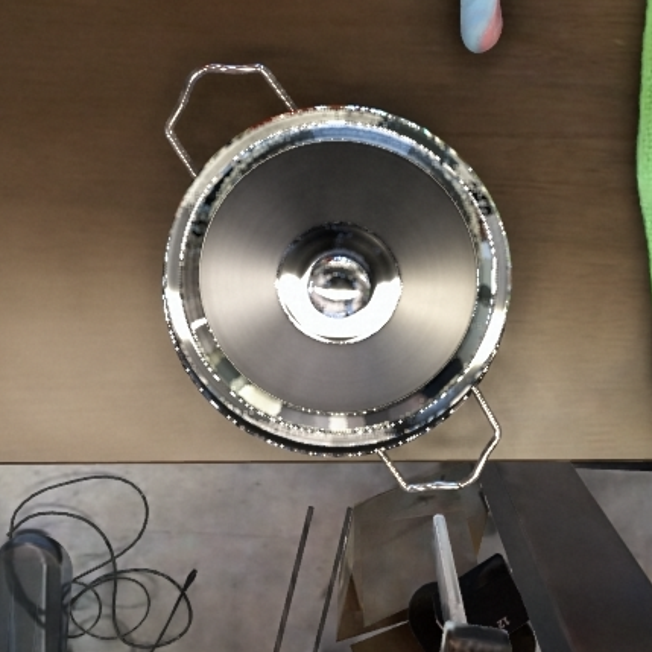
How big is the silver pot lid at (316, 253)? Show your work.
True span ≈ 9.8 cm
Endpoints: (215, 153), (460, 397)
Apparent span = √((460 - 215)² + (397 - 153)²) = 346 px
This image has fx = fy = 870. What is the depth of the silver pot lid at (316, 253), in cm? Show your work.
Distance from the camera = focal length × true span / apparent span = 870 × 9.8 / 346 = 24.6 cm
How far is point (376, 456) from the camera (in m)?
0.291
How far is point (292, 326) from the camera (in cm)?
24.8
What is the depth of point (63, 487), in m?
1.004
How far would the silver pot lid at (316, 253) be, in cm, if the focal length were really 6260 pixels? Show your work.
Distance from the camera = focal length × true span / apparent span = 6260 × 9.8 / 346 = 177.3 cm
